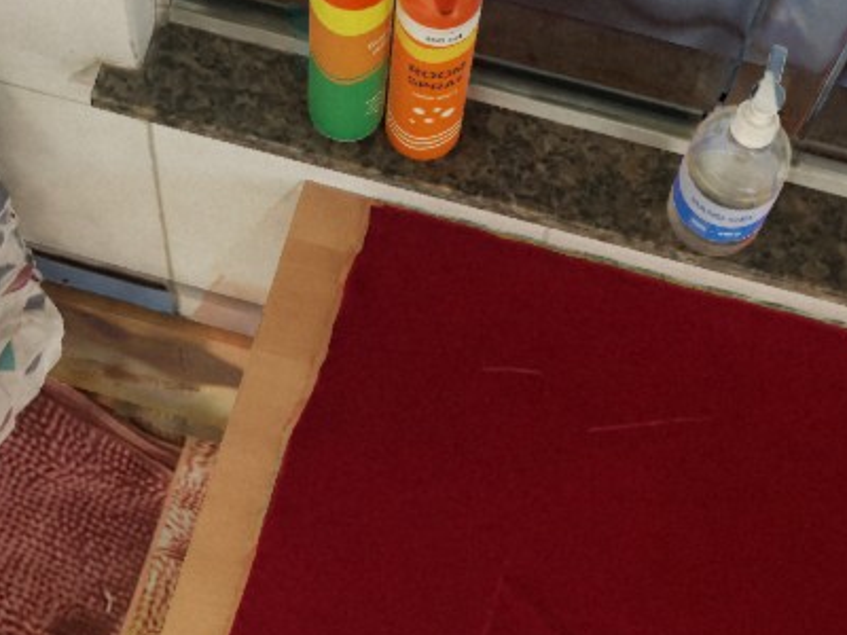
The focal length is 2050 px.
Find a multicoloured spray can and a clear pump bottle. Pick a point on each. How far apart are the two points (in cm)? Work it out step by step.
Multicoloured spray can: at (337, 47), depth ≈ 136.1 cm
Clear pump bottle: at (727, 170), depth ≈ 135.9 cm
Difference across the image ≈ 27.1 cm
Depth difference = 136.1 - 135.9 = 0.2 cm
Distance = sqrt(difference across the image^2 + depth difference^2) = sqrt(27.1^2 + 0.2^2) = 27.1 cm
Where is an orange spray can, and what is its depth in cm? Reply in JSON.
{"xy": [439, 96], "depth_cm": 139.3}
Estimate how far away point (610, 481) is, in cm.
151.9
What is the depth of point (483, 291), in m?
1.567
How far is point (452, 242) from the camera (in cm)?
158.0
